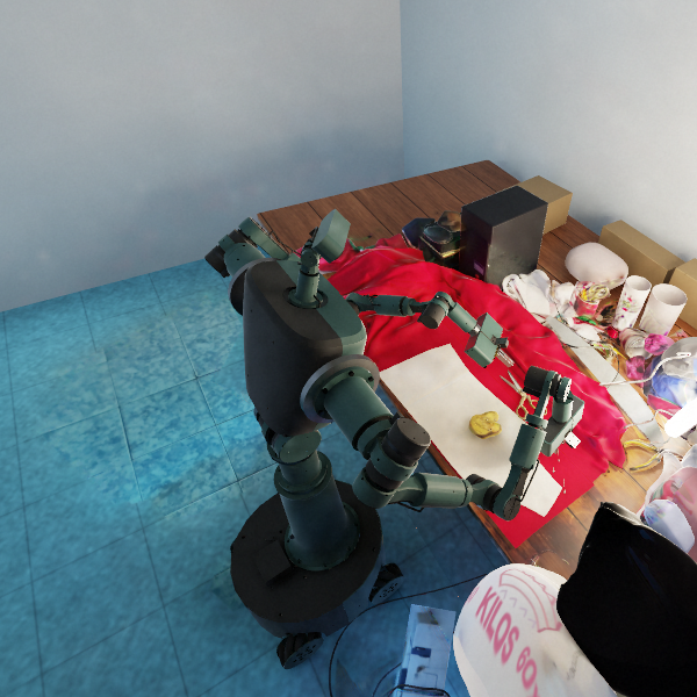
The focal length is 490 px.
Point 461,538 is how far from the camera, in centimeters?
192

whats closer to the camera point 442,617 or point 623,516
point 623,516

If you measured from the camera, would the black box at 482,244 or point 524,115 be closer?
black box at 482,244

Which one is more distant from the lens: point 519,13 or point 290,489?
point 519,13

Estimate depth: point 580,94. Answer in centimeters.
181

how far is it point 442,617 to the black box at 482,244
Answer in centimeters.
120

